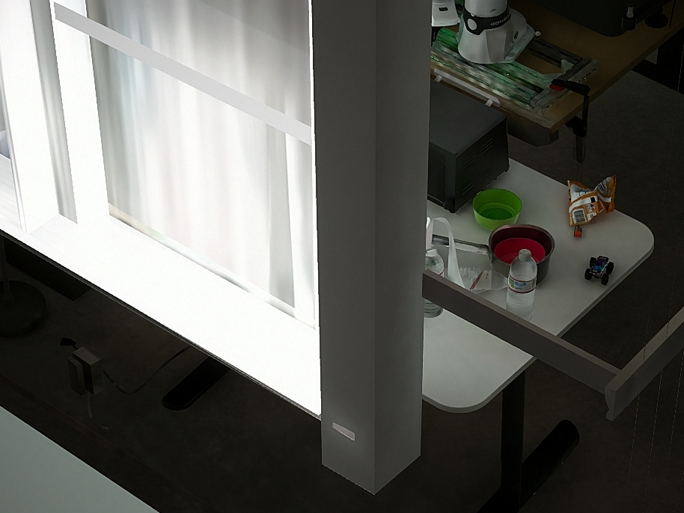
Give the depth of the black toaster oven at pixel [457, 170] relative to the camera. 4.62 m
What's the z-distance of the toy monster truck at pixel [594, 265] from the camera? 4.53 m
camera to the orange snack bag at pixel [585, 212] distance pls 4.70 m
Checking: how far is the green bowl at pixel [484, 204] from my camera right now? 4.75 m
